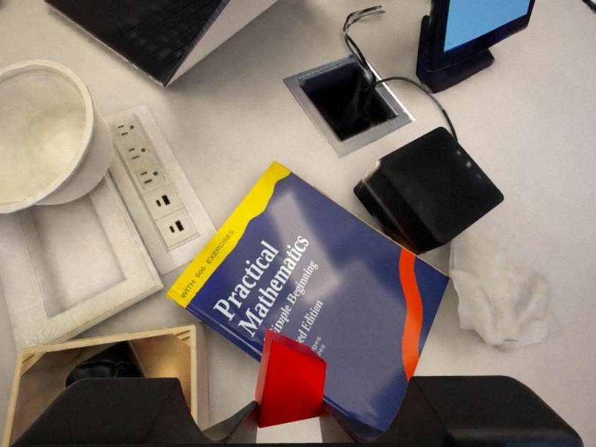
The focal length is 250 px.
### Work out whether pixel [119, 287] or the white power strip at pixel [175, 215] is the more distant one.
white power strip at pixel [175, 215]

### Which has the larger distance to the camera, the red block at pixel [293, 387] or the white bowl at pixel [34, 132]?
white bowl

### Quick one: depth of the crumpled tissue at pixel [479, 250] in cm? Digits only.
35.6

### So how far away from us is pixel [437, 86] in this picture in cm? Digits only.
45.6

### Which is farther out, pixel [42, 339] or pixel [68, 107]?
pixel [68, 107]

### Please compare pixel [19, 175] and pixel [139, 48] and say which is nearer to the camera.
pixel [19, 175]

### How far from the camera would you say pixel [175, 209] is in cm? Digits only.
29.7

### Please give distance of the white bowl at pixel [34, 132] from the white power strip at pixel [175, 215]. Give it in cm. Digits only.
18.0

